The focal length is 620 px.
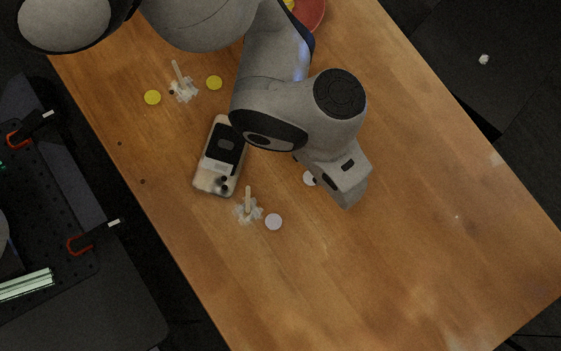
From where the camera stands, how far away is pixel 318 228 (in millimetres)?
1051

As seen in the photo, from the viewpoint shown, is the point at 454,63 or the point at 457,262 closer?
the point at 457,262

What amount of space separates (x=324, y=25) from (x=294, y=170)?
0.993 feet

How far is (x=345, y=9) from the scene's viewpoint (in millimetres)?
1199

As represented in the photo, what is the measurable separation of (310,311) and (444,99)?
472mm

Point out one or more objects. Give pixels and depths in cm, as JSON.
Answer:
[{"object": "smartphone", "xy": [212, 173], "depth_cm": 105.0}]

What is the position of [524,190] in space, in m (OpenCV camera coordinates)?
(0.440, 0.027, 1.113)

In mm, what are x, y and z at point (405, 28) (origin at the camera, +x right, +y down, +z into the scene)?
(425, -499, 2091)

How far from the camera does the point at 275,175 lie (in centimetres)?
107.4

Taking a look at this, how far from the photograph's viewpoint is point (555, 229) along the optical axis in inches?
43.07

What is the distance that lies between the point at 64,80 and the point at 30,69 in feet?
2.997

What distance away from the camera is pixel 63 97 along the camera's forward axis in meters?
1.883

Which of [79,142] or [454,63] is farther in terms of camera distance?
[79,142]

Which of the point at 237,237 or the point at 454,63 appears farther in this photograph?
the point at 454,63

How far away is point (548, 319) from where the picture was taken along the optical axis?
1.812m

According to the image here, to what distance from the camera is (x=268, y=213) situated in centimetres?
105.0

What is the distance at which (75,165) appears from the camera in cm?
103.7

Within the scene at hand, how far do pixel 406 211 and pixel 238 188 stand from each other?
0.296 m
